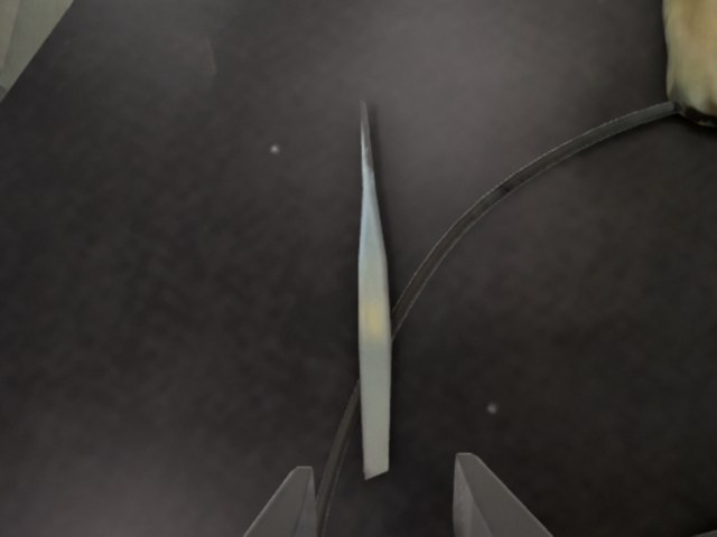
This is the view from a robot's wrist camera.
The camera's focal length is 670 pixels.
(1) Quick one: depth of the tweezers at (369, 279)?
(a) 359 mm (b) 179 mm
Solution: (b)
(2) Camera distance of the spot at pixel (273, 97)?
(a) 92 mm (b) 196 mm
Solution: (b)
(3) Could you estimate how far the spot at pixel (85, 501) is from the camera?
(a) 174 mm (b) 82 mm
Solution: (a)
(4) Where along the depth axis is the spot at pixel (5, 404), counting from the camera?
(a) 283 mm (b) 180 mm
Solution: (b)
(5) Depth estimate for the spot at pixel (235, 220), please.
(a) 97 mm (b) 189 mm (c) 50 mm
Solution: (b)
